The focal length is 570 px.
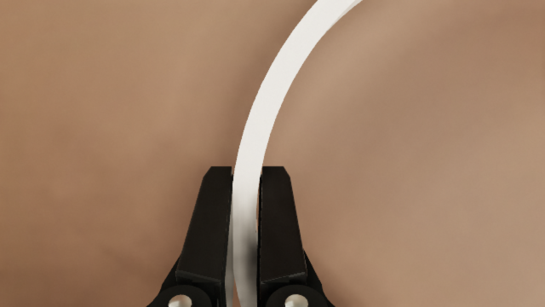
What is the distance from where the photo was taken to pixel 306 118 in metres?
0.189

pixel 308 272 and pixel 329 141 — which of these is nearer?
pixel 308 272

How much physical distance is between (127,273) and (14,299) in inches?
1.57

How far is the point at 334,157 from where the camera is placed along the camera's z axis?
189mm

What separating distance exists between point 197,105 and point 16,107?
61mm

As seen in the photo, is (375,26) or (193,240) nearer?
(193,240)

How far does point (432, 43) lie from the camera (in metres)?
0.187

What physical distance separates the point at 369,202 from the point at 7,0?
0.454 feet

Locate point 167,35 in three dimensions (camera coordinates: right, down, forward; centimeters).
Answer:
(-3.5, -3.9, 19.0)

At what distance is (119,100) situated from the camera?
0.191 meters

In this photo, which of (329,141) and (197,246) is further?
(329,141)

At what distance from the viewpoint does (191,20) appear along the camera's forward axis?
19.0cm

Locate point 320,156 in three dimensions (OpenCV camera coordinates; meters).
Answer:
(0.016, 0.001, 0.189)

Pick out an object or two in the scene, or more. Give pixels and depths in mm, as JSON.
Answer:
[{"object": "white semicircular bracket", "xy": [246, 182], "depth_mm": 139}]

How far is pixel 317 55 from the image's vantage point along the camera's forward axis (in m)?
0.189

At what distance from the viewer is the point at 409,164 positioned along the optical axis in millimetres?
188

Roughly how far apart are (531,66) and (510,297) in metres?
0.075

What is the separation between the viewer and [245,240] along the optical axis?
0.140 metres
